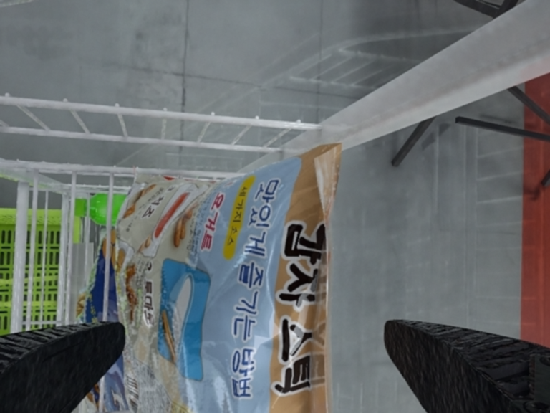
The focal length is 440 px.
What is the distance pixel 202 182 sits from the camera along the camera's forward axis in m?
0.203

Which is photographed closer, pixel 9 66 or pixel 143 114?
pixel 143 114

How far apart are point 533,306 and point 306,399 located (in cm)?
164.3

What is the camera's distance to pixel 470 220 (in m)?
1.446

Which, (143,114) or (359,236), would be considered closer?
(143,114)

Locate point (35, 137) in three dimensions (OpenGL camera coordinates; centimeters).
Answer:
(-61.5, 17.7, -111.8)

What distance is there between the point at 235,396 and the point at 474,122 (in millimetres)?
1287

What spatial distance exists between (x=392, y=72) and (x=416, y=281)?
0.669 metres

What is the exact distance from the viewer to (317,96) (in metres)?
1.323

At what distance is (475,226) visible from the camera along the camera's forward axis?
1.451m

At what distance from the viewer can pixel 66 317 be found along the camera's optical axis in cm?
29.2

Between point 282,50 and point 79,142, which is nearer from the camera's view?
point 79,142

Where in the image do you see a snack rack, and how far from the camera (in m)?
(469, 78), 0.126 m

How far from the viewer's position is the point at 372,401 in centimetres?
133.2

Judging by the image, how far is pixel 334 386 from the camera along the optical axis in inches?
51.25

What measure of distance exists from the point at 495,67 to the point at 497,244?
153.0 centimetres

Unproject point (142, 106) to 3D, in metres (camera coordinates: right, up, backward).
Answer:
(-0.361, 0.273, -1.190)

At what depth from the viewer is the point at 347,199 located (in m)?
1.336
